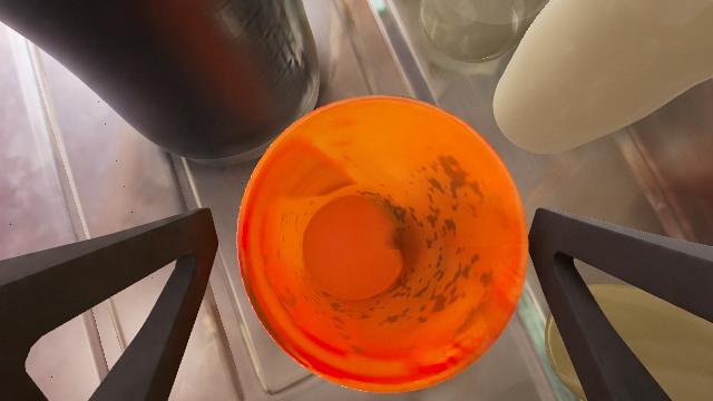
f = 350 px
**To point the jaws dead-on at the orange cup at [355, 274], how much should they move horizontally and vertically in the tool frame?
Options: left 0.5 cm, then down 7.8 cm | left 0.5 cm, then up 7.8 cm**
left 0.5 cm, then down 7.8 cm

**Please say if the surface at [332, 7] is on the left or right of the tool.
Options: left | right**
left

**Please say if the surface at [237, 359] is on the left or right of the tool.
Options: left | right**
left

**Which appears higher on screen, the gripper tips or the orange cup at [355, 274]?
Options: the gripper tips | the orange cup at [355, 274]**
the gripper tips

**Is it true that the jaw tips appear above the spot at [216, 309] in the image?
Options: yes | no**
yes

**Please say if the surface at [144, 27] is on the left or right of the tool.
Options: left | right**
left

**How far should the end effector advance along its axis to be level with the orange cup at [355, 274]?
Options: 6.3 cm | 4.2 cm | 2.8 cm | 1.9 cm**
6.3 cm

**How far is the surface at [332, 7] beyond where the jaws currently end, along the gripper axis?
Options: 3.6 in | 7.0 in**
7.0 in

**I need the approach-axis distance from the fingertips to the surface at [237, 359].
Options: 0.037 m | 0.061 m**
0.037 m

